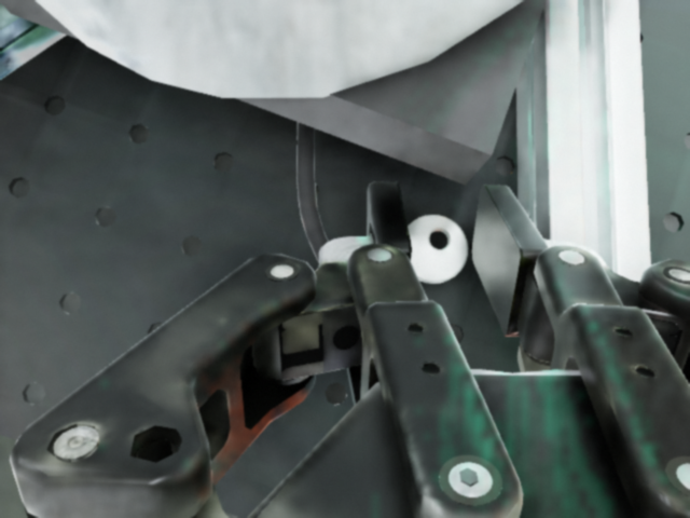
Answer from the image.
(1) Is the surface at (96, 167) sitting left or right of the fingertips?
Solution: left
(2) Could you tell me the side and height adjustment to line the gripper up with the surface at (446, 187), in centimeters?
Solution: 0.6 right, then 0.1 up
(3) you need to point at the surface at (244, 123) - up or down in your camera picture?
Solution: up
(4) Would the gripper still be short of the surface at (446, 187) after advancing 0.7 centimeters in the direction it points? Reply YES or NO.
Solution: YES
